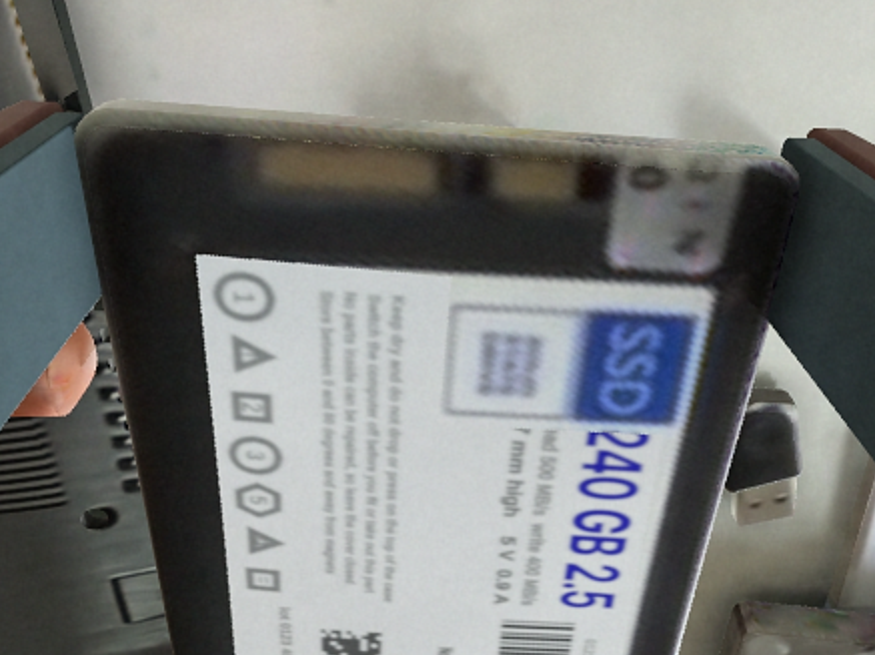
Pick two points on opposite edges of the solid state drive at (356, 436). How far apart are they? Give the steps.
Physical size ≈ 7.5 cm
Edges: (126, 420), (730, 463)
Size in the image = sqrt((730 - 126)^2 + (463 - 420)^2) = 606 px
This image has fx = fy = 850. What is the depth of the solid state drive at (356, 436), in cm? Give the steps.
Distance from the camera = focal length * physical size / size in the image = 850 * 7.5 / 606 = 10.5 cm
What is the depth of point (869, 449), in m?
0.074
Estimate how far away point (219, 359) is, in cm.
9.9
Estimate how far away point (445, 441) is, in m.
0.105
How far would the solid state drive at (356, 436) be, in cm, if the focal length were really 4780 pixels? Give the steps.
Distance from the camera = focal length * physical size / size in the image = 4780 * 7.5 / 606 = 59.2 cm
